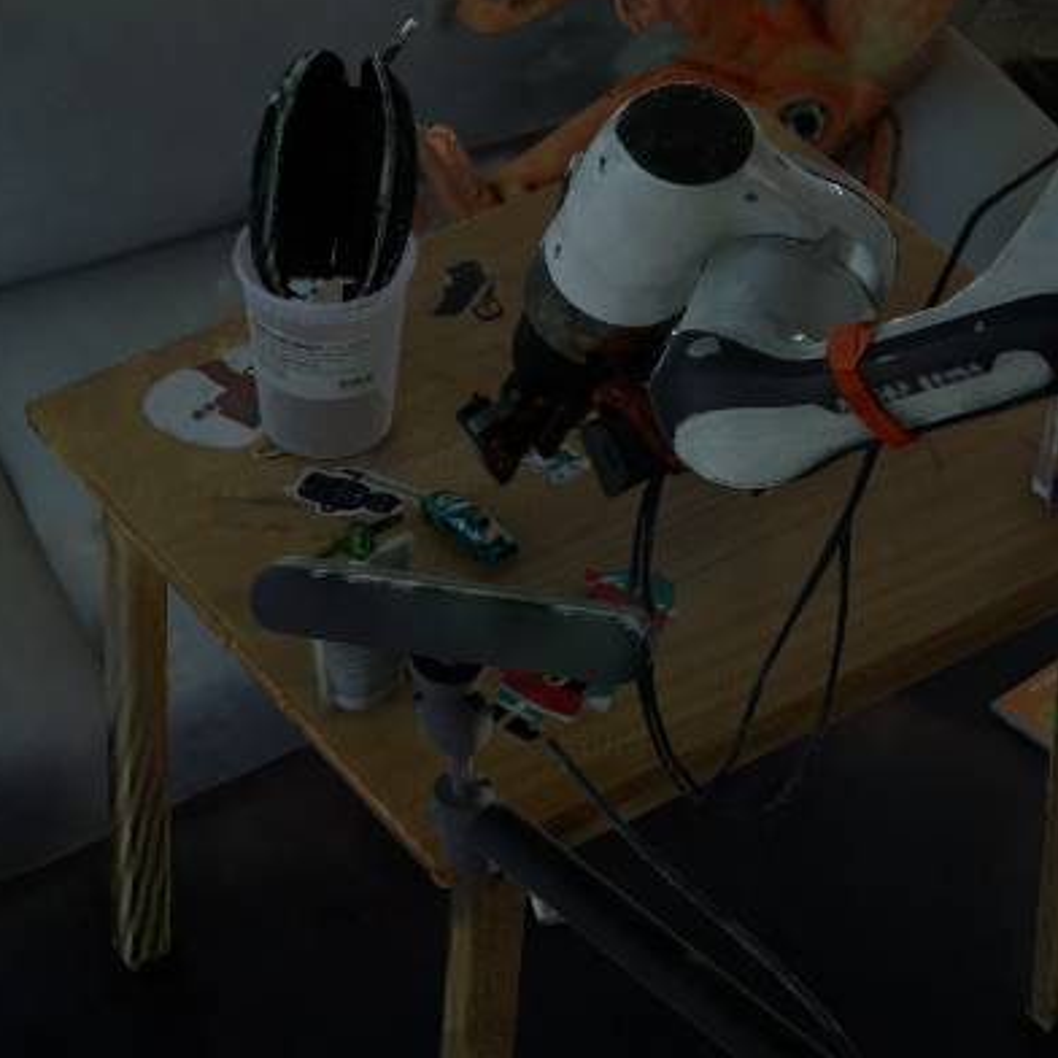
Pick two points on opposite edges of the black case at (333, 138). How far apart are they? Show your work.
Real size ~ 14.4 cm
Opposite edges: (333, 51), (333, 280)
Size in pixels = 280 - 51 = 229 px
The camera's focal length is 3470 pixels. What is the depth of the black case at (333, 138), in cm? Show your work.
Depth = focal length * real size / size in pixels = 3470 * 14.4 / 229 = 218.2 cm
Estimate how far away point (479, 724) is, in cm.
150.8
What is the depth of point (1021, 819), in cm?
270.0
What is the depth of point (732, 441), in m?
1.801
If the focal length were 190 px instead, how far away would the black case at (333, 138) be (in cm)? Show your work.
Depth = focal length * real size / size in pixels = 190 * 14.4 / 229 = 11.9 cm
